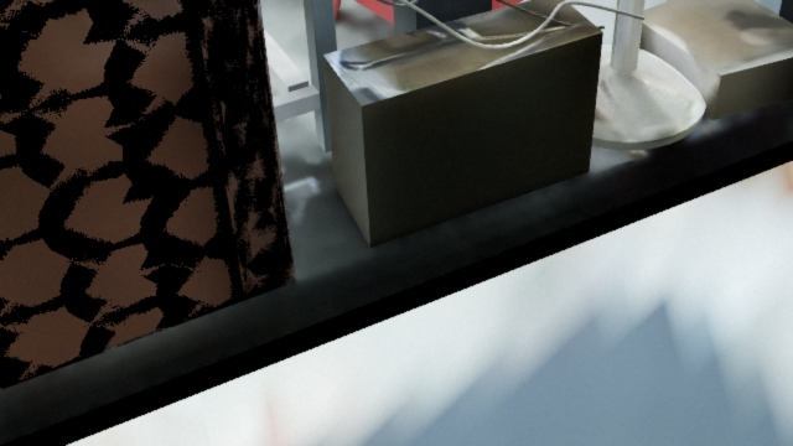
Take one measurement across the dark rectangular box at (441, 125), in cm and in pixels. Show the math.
True size ≈ 45.4 cm
Edge pixels: (332, 154), (598, 85)
Apparent size = √((598 − 332)² + (154 − 85)²) = 275 px
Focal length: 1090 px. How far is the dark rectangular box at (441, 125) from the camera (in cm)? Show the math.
Distance = focal length × true size ÷ apparent size = 1090 × 45.4 ÷ 275 = 179.9 cm
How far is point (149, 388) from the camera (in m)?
1.565
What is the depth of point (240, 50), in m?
1.431
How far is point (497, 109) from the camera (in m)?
1.727
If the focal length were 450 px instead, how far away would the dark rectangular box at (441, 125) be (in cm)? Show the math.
Distance = focal length × true size ÷ apparent size = 450 × 45.4 ÷ 275 = 74.3 cm
